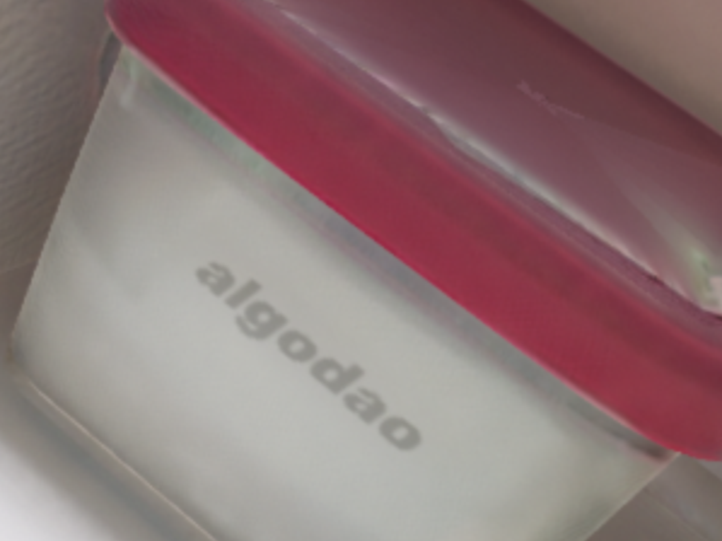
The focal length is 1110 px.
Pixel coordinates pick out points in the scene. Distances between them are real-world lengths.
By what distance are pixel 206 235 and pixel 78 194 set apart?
0.028 meters

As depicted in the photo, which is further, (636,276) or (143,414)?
(143,414)

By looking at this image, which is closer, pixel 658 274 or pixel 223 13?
pixel 223 13

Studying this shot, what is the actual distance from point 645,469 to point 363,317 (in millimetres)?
49

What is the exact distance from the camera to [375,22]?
22.2 centimetres

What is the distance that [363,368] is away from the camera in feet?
0.586

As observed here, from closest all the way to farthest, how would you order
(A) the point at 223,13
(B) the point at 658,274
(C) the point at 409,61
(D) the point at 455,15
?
1. (A) the point at 223,13
2. (B) the point at 658,274
3. (C) the point at 409,61
4. (D) the point at 455,15

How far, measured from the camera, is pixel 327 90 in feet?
0.535

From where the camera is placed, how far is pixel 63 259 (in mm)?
197

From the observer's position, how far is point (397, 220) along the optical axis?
0.532 ft

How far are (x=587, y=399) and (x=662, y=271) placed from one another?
0.040 m

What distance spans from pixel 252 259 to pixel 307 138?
0.026 m

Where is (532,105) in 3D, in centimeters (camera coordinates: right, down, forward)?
(3.6, -3.5, 23.7)

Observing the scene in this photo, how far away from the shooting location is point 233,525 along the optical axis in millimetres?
200

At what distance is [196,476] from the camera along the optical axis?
0.656 ft

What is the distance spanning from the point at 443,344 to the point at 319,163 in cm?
3.4

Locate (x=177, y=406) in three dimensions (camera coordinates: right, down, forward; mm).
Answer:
(-33, 24, 196)

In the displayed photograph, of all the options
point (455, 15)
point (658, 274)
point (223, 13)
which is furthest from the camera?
point (455, 15)

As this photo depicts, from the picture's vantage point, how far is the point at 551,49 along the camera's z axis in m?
0.300

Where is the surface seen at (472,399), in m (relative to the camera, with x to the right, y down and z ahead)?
(0.017, 0.020, 0.173)

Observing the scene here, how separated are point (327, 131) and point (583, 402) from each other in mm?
55

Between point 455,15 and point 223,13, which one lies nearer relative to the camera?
point 223,13

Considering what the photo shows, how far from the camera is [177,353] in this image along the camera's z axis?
7.57 inches
